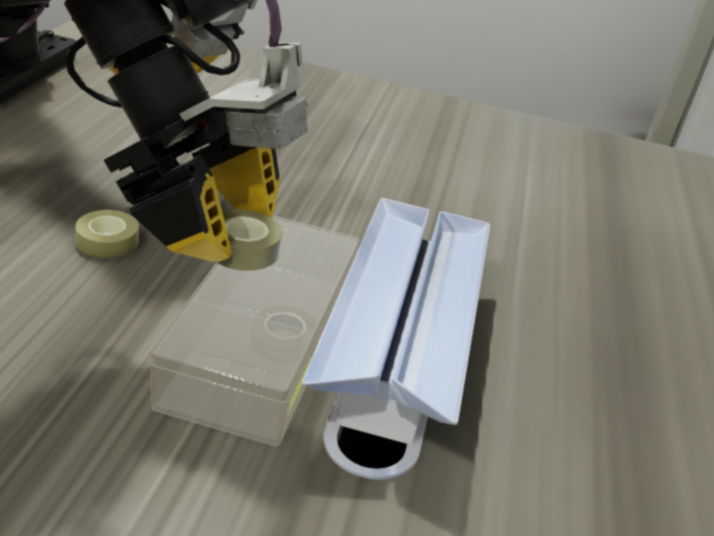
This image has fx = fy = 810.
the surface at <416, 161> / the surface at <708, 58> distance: 59.2 in
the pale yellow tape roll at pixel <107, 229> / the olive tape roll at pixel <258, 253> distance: 9.7 in
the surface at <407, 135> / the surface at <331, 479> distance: 23.0 in
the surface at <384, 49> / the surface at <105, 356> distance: 75.8 in
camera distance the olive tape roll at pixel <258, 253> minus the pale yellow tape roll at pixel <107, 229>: -7.2 in
